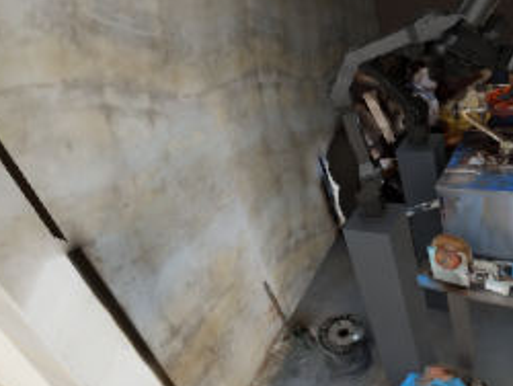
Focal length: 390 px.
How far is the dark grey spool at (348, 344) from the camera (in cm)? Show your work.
Real span: about 15.8 cm
Edge pixels: (324, 353), (362, 340)
Span in the image = sqrt((362 - 324)^2 + (353 - 340)^2) = 40 px
Distance from the camera = focal length * real span / span in the image = 390 * 15.8 / 40 = 154.1 cm
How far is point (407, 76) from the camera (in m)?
2.368
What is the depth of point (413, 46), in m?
1.226
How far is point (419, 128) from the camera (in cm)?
140.6
